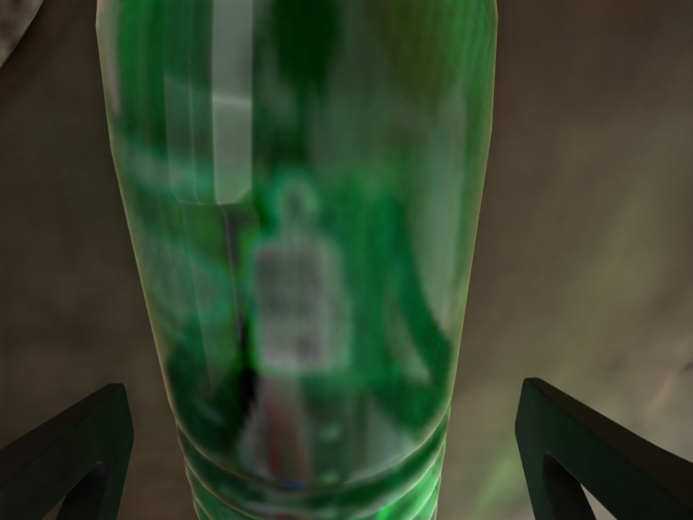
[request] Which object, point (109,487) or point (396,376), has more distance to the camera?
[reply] point (109,487)
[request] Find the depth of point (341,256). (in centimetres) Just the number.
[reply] 6.6
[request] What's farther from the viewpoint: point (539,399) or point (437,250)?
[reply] point (539,399)
